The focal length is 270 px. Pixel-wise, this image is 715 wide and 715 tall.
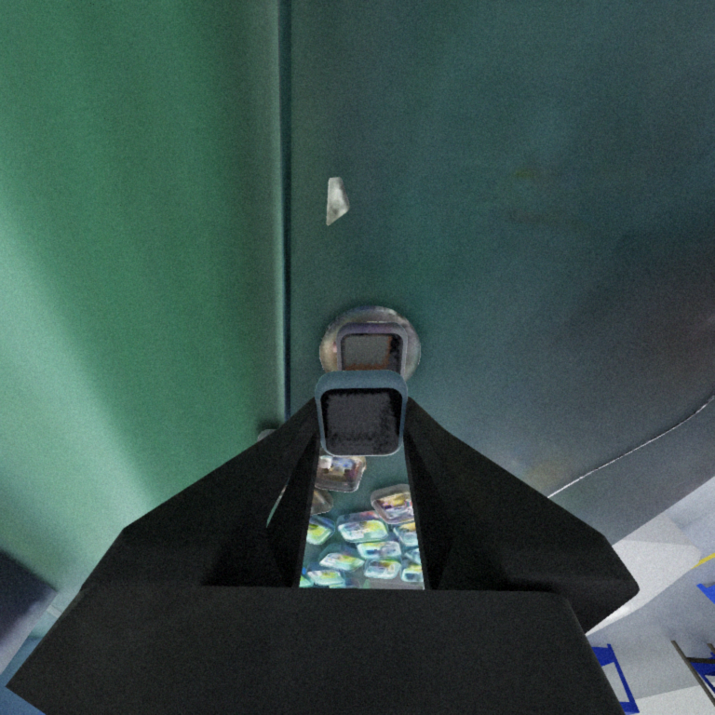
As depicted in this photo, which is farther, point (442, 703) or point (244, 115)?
point (244, 115)

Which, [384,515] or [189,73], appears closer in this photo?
[189,73]

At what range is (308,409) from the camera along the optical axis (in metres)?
0.10

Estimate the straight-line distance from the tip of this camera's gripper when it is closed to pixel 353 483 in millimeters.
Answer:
124

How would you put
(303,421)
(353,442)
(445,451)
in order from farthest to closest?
(353,442)
(303,421)
(445,451)

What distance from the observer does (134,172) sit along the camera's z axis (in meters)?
0.11

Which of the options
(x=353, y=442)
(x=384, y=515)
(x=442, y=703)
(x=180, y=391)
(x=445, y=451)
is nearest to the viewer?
(x=442, y=703)

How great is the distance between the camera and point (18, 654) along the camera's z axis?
0.49 metres

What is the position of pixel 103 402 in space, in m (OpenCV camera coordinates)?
(-0.174, 0.031, 0.182)

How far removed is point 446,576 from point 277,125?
6.16 inches

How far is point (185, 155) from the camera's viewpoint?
10.8 cm

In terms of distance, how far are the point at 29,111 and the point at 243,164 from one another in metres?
0.08

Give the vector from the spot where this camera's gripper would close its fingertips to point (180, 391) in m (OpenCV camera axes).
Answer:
(-0.119, 0.000, 0.058)

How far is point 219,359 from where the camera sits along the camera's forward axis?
0.529 ft

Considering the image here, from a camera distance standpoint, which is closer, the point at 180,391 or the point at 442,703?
the point at 442,703

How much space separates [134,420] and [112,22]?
20.3 cm

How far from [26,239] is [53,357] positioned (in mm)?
72

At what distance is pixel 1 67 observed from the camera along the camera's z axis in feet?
0.31

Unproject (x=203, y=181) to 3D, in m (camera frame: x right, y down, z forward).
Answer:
(-0.066, -0.075, 0.113)

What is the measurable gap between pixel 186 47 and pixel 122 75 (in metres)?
0.03

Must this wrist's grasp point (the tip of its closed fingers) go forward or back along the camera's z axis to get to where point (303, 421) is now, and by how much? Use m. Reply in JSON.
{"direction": "back", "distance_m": 0.030}

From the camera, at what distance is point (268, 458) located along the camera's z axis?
66mm

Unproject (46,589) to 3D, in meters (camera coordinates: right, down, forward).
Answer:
(-0.421, 0.314, 0.359)

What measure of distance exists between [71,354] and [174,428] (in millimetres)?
75

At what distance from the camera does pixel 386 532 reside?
244 mm

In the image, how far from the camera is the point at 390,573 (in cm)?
29.4

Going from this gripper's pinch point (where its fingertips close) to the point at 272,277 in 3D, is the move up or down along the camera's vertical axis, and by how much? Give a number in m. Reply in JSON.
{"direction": "up", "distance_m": 0.063}
